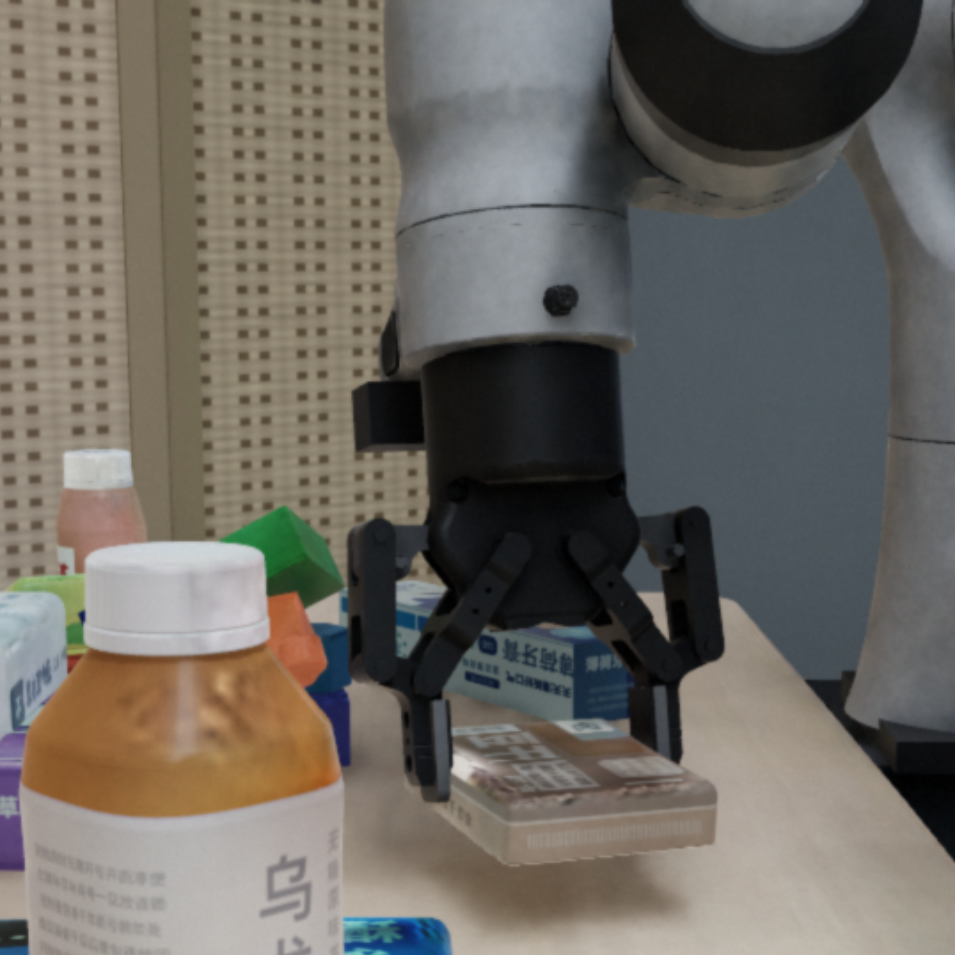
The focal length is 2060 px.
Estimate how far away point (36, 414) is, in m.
1.697
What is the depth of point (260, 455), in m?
1.828
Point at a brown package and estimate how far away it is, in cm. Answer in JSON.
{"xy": [611, 799], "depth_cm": 71.0}
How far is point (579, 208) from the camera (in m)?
0.739
